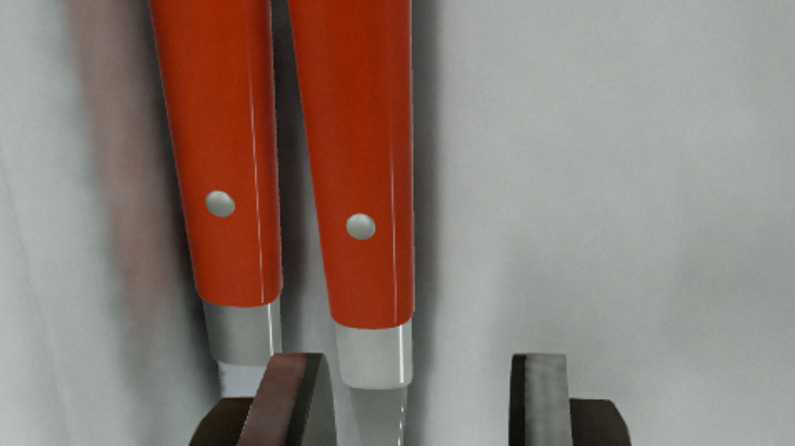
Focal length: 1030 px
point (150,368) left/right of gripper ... Left.
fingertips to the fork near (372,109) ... 5 cm.
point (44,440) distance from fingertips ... 12 cm.
